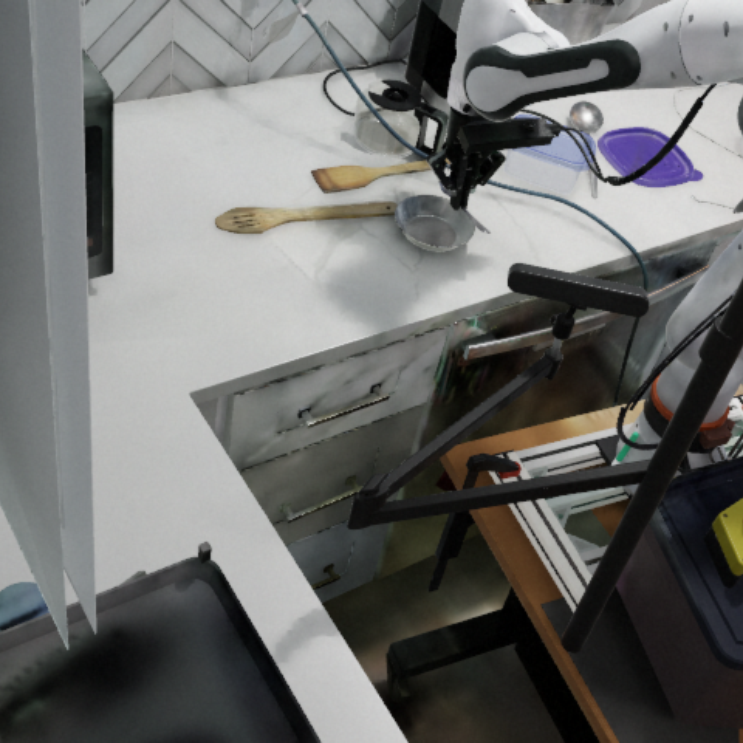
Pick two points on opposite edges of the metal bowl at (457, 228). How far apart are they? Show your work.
Physical size: about 11.5 cm
Edge pixels: (408, 197), (457, 246)
Size in the image = sqrt((457 - 408)^2 + (246 - 197)^2) = 69 px
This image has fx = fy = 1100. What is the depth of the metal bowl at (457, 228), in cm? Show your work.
Depth = focal length * physical size / size in the image = 1100 * 11.5 / 69 = 183.3 cm
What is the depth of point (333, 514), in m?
1.961
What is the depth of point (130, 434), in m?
1.397
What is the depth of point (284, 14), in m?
1.924
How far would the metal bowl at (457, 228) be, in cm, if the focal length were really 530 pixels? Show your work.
Depth = focal length * physical size / size in the image = 530 * 11.5 / 69 = 88.3 cm
